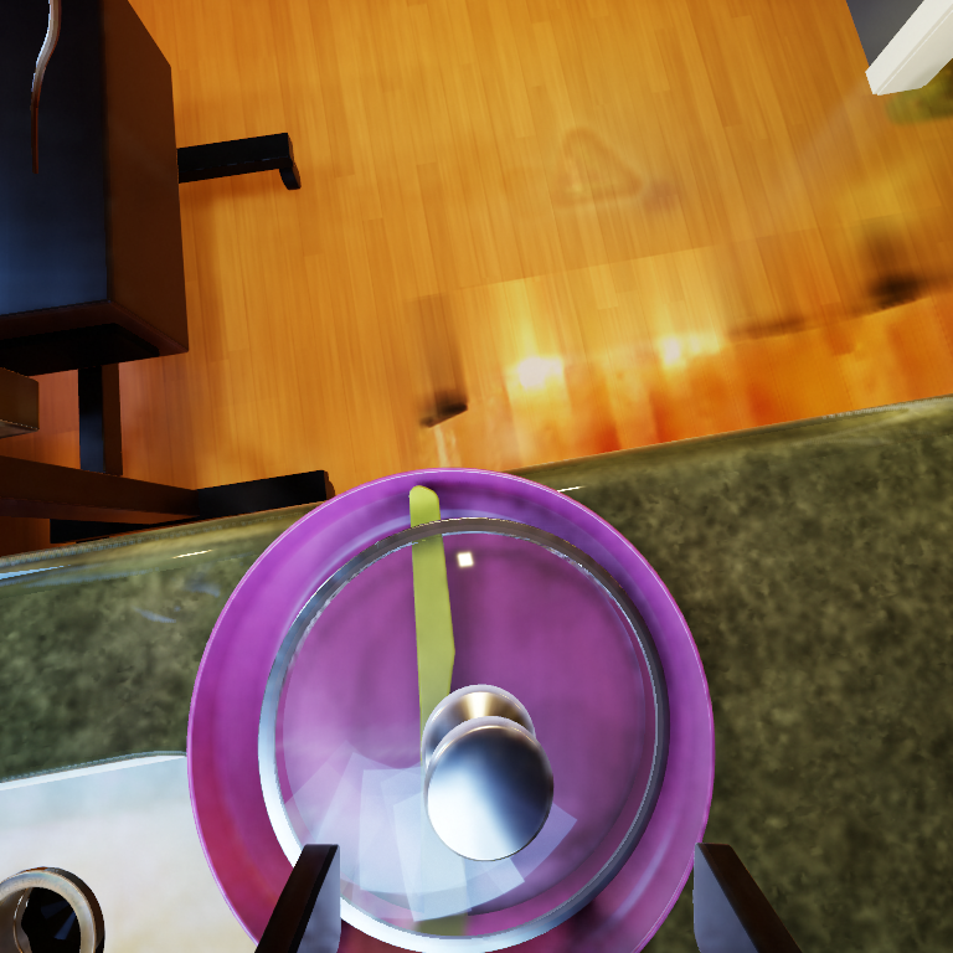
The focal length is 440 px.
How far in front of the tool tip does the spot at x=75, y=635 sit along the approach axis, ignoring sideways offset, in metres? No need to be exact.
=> About 0.08 metres along the axis.
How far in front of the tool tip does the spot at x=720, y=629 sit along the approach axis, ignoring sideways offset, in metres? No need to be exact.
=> About 0.08 metres along the axis.
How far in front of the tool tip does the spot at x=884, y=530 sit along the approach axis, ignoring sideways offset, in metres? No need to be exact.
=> About 0.09 metres along the axis.
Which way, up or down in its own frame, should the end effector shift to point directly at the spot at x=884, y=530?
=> In the gripper frame, the vertical direction toward the spot at x=884, y=530 is up.
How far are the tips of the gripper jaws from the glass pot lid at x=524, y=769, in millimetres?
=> Close to 18 millimetres.
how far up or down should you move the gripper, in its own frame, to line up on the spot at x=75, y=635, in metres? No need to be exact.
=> The up/down move of the end effector in its own frame that lines it up with the spot at x=75, y=635 is 0.02 metres up.
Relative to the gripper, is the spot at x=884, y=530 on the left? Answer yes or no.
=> no
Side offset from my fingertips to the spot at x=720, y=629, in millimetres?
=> 92 millimetres to the right to line up with the spot at x=720, y=629.
